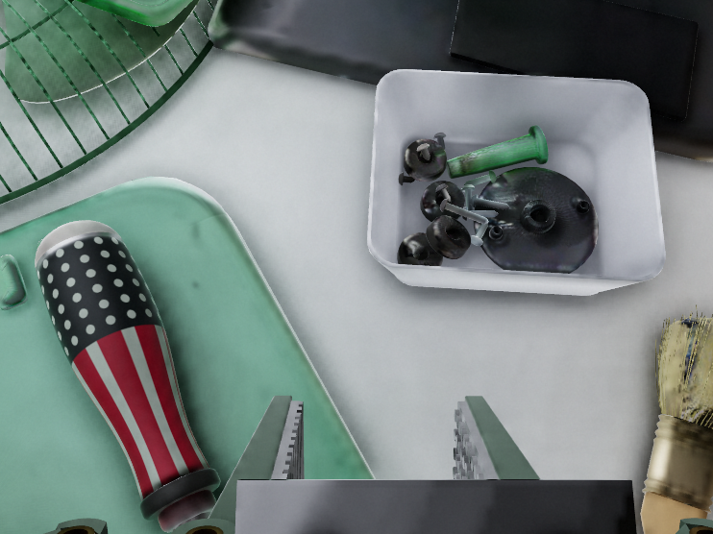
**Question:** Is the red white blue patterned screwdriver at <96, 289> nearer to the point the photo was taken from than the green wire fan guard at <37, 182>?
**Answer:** Yep.

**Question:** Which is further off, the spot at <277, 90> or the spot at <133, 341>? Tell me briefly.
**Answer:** The spot at <277, 90> is farther.

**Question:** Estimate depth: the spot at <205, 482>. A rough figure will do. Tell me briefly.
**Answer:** Approximately 9in.

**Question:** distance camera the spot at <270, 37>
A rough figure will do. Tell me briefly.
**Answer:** The spot at <270, 37> sits about 13in away.

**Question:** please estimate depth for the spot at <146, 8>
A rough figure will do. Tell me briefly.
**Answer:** Around 12in.

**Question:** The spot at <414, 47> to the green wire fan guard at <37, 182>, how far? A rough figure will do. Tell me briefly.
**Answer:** Looks like 7in.

